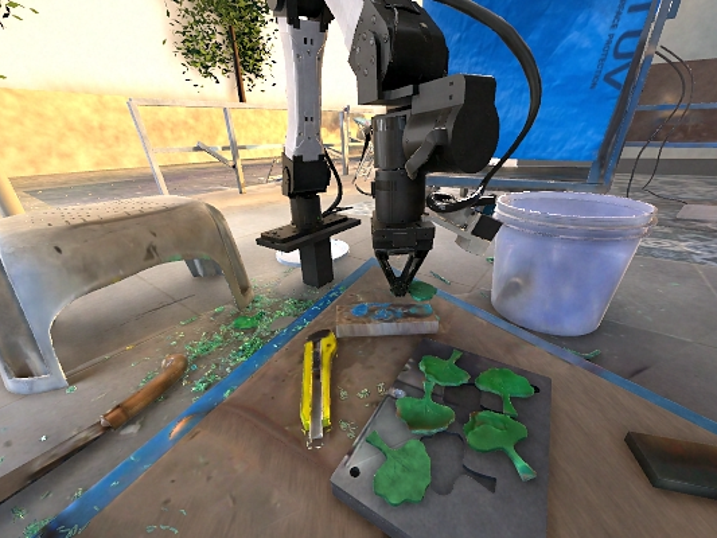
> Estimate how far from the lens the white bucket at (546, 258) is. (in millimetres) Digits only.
422
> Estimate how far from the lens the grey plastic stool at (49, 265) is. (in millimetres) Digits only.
359
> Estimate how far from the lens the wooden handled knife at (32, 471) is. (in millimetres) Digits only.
277
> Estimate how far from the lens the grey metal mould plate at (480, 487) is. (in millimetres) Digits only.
210
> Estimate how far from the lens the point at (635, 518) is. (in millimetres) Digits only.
204
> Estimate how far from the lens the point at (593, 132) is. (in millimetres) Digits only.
831
